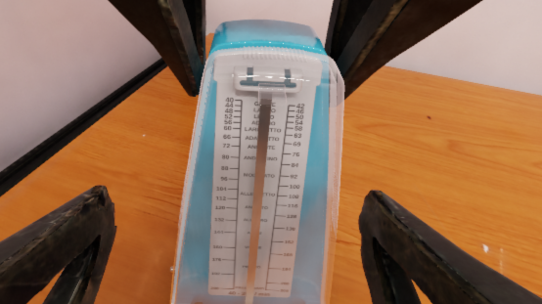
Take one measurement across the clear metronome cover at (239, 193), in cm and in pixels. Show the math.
True size ≈ 5.2 cm
Opposite edges: (183, 187), (338, 204)
Size in pixels = √((338 − 183)² + (204 − 187)²) = 156 px
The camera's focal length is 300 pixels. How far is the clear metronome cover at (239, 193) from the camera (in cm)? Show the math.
Depth = focal length × true size / size in pixels = 300 × 5.2 / 156 = 10.0 cm
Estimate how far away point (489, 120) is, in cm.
41.4
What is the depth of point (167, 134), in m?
0.357
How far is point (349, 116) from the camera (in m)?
0.405
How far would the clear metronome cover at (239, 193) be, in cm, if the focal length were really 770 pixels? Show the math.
Depth = focal length × true size / size in pixels = 770 × 5.2 / 156 = 25.7 cm
